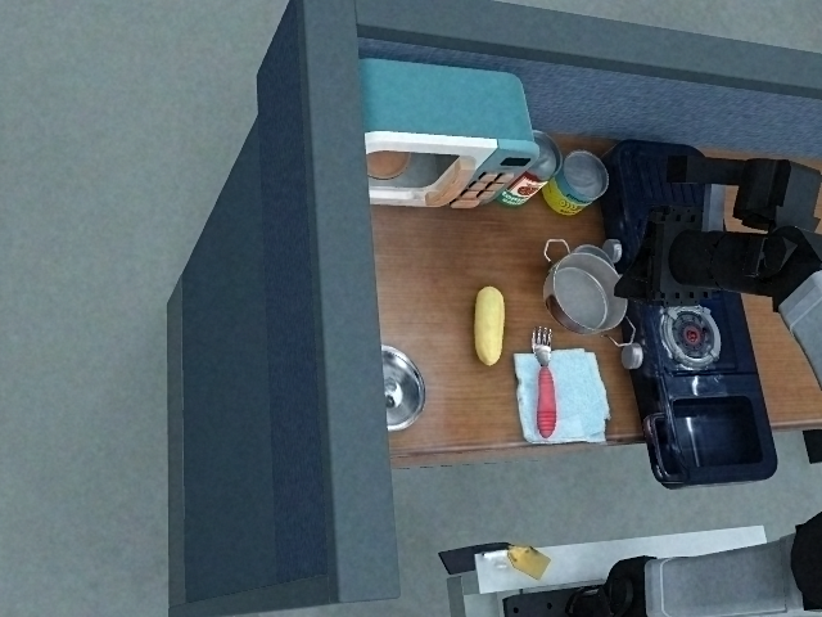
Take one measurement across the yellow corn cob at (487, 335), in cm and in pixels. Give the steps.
Actual span ≈ 9.0 cm
Endpoints: (486, 364), (491, 286)
Span in the image = √((491 - 486)² + (364 - 286)²) = 78 px
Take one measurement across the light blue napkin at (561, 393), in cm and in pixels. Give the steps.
Actual span ≈ 10.8 cm
Endpoints: (558, 349), (566, 441)
Span in the image = √((566 - 558)² + (441 - 349)²) = 92 px
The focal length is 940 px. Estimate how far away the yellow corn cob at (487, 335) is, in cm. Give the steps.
Distance from the camera = focal length · actual span / span in the image = 940 · 9.0 / 78 = 108.5 cm
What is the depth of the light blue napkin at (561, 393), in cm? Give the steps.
Distance from the camera = focal length · actual span / span in the image = 940 · 10.8 / 92 = 110.3 cm
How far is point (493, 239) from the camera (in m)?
1.114
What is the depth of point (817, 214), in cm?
134.2
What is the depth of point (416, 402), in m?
1.002
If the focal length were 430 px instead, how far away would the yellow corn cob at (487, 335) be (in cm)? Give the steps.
Distance from the camera = focal length · actual span / span in the image = 430 · 9.0 / 78 = 49.6 cm
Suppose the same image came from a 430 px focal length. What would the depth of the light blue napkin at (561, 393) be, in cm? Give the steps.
Distance from the camera = focal length · actual span / span in the image = 430 · 10.8 / 92 = 50.5 cm
